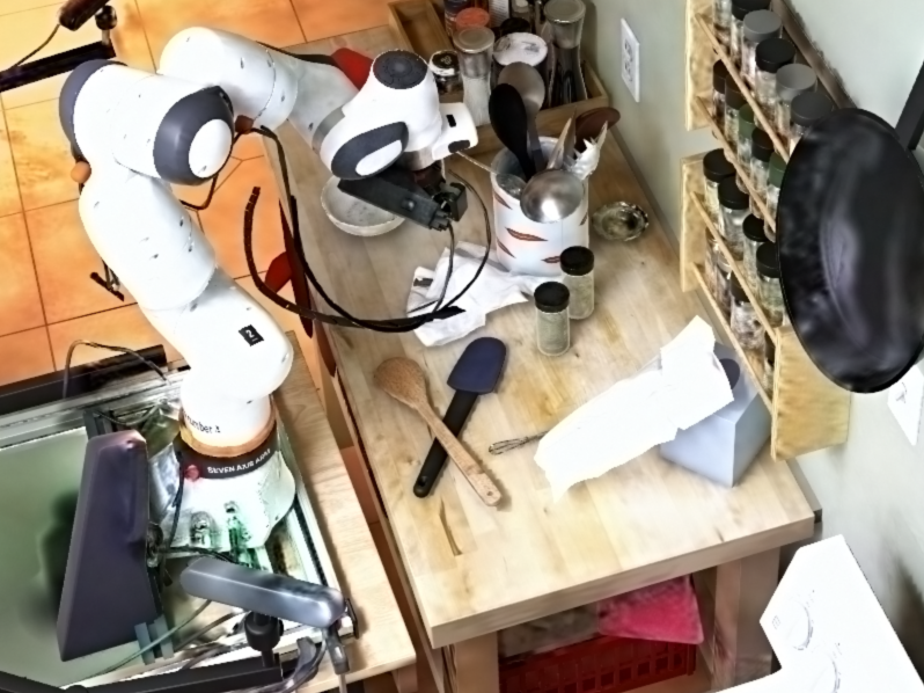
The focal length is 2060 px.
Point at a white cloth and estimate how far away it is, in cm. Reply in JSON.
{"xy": [645, 398], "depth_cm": 272.8}
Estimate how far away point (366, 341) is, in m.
2.963
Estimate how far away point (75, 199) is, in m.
4.541
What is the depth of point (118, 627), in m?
2.615
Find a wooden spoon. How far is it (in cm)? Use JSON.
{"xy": [393, 371], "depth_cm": 290.2}
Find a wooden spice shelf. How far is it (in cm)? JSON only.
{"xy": [800, 386], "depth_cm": 244.9}
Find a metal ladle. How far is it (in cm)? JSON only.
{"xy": [552, 185], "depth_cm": 277.9}
